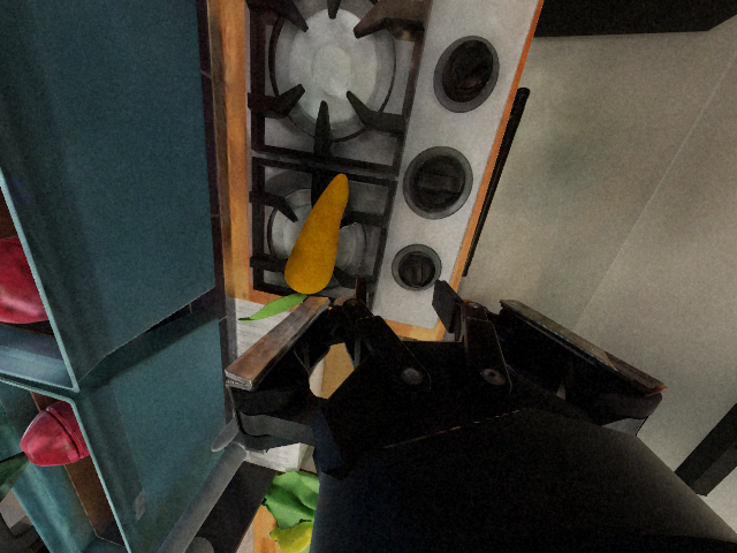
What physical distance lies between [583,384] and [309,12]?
288 millimetres

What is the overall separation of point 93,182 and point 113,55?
6.7 centimetres

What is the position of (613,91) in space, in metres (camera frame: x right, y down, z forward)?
(0.650, -0.491, 0.592)

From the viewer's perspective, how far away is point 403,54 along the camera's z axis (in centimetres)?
17.4

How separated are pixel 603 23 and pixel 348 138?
81.3 centimetres

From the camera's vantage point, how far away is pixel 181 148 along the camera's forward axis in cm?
16.5

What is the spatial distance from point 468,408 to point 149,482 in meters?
0.286

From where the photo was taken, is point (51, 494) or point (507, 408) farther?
point (51, 494)

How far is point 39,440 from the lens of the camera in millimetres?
151

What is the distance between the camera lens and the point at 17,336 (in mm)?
141

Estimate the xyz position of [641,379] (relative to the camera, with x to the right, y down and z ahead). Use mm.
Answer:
(89, 34, 72)

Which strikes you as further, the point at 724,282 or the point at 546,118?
the point at 724,282

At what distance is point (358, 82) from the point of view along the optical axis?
178 millimetres

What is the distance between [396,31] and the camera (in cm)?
16.4

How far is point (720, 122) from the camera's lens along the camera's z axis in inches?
22.81

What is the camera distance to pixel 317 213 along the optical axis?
177 mm

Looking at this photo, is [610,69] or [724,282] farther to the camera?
[724,282]
